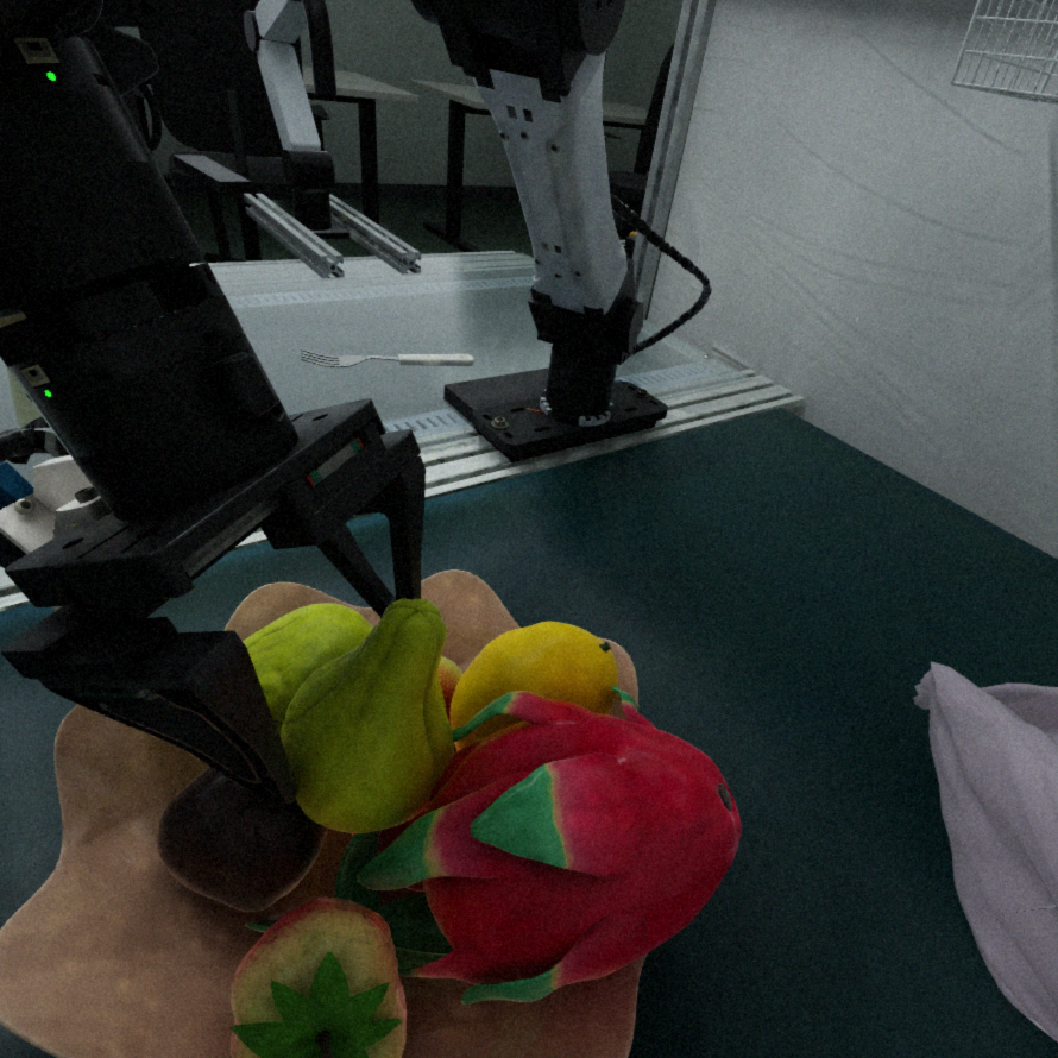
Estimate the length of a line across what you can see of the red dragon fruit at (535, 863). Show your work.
Actual size ≈ 11.0 cm
Opposite edges: (430, 977), (661, 729)
Apparent size = √((661 - 430)² + (977 - 729)²) = 339 px
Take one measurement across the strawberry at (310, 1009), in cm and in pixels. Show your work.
Actual size ≈ 5.2 cm
Opposite edges: (229, 1026), (404, 990)
Apparent size = √((404 - 229)² + (1026 - 990)²) = 179 px
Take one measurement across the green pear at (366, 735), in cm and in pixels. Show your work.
Actual size ≈ 6.6 cm
Opposite edges: (361, 644), (373, 832)
Apparent size = √((373 - 361)² + (832 - 644)²) = 188 px
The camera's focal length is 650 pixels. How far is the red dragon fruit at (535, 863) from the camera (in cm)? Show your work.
Depth = focal length · actual size / apparent size = 650 · 11.0 / 339 = 21.1 cm
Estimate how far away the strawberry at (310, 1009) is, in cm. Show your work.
Depth = focal length · actual size / apparent size = 650 · 5.2 / 179 = 18.9 cm
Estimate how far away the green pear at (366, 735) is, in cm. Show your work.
Depth = focal length · actual size / apparent size = 650 · 6.6 / 188 = 22.8 cm
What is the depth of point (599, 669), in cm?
28.3
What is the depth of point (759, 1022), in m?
0.270
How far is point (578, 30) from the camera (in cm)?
29.0
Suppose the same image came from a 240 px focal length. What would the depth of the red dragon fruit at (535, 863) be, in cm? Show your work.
Depth = focal length · actual size / apparent size = 240 · 11.0 / 339 = 7.8 cm
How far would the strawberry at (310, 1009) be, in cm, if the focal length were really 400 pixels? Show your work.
Depth = focal length · actual size / apparent size = 400 · 5.2 / 179 = 11.6 cm
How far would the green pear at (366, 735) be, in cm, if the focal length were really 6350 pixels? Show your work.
Depth = focal length · actual size / apparent size = 6350 · 6.6 / 188 = 222.9 cm
